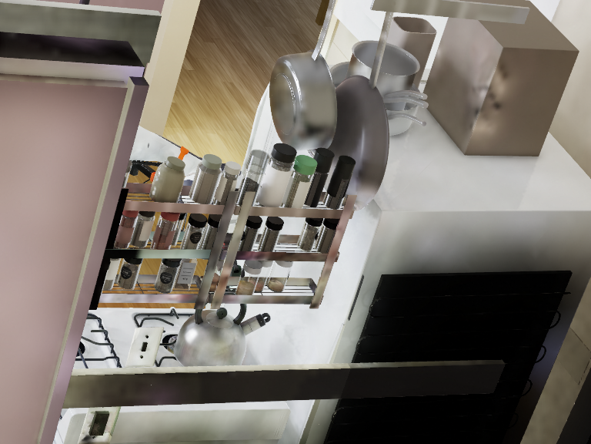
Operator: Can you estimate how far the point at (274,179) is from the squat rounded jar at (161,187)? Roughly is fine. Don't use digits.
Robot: One foot.
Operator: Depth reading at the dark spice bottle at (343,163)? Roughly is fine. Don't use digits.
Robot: Thirteen feet.
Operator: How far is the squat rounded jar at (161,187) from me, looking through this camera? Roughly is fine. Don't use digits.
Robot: Twelve feet.
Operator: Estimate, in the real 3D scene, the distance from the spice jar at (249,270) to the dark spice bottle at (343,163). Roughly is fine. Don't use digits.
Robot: One foot.
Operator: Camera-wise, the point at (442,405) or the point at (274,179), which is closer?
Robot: The point at (274,179).
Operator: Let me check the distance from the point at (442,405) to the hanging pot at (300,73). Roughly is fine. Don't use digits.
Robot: Four feet.
